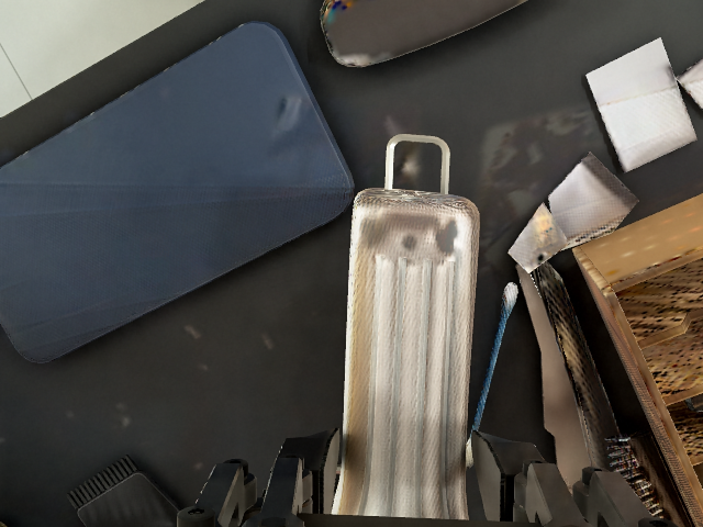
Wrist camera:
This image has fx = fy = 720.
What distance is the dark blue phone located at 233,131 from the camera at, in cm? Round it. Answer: 27cm.
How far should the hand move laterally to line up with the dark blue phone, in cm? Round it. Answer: Left 6cm.
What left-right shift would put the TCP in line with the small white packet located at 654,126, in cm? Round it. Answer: Right 9cm.
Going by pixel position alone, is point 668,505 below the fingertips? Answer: Yes.
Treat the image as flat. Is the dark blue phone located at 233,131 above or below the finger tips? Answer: Above.
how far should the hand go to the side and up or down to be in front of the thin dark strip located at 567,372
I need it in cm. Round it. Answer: Right 6cm, then up 1cm.
